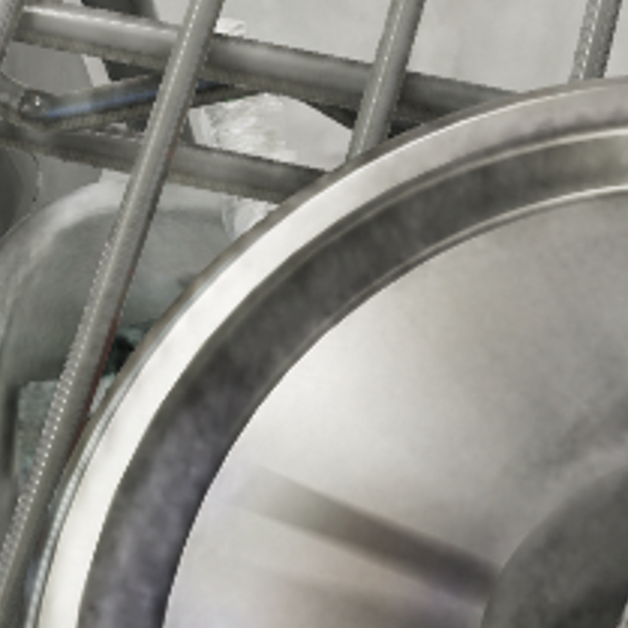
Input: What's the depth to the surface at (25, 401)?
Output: About 0.692 metres.
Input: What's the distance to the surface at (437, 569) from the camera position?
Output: About 0.132 metres.
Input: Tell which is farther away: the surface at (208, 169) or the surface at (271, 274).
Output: The surface at (208, 169).
